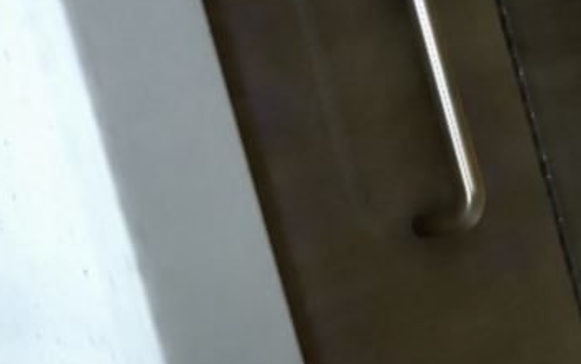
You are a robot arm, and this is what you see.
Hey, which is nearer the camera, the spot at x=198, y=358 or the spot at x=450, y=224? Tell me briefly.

The spot at x=198, y=358.

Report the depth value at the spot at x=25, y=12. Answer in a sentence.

That's 173 millimetres.

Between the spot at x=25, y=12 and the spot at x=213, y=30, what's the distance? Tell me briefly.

Around 61 millimetres, point to point.

